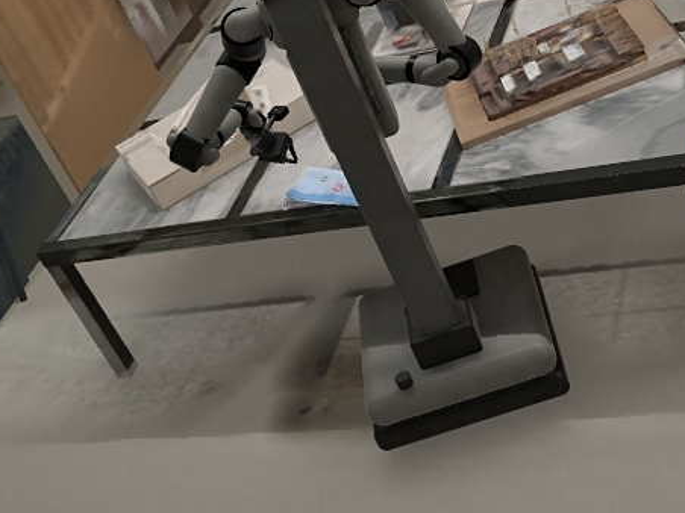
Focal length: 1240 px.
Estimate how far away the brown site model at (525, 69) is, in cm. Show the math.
Real size: about 61.8 cm
Endpoints: (445, 101), (665, 15)
Size in pixels = sqrt((665 - 445)^2 + (101 - 15)^2) = 236 px
Depth = focal length * real size / size in pixels = 1240 * 61.8 / 236 = 324.7 cm
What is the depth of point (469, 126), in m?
3.169
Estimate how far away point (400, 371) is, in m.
2.996
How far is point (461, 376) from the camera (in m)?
2.913
